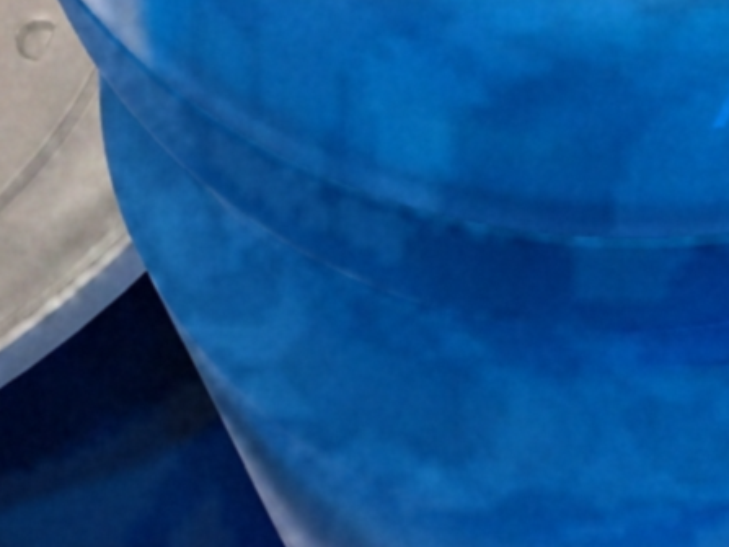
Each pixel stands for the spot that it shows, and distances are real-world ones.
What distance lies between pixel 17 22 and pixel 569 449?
0.560 feet

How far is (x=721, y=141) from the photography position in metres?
0.080

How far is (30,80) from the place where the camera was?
0.892 feet

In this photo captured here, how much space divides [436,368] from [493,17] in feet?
0.164

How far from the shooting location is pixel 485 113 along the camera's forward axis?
0.262 ft

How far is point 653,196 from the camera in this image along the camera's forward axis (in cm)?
8.4

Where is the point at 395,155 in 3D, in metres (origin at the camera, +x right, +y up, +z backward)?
(0.001, 0.005, -0.086)

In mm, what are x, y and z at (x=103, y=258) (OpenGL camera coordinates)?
(-28, 2, -206)

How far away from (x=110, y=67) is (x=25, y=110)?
17.3cm

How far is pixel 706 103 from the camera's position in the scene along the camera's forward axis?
0.077 metres

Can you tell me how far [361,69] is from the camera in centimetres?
8.0

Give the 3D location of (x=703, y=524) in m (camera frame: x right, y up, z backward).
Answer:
(0.024, -0.018, -0.135)

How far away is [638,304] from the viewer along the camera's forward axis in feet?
0.315

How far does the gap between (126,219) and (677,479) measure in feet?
0.145

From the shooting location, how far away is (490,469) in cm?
12.7

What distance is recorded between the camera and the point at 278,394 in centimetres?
13.2

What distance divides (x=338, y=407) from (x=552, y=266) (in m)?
0.039
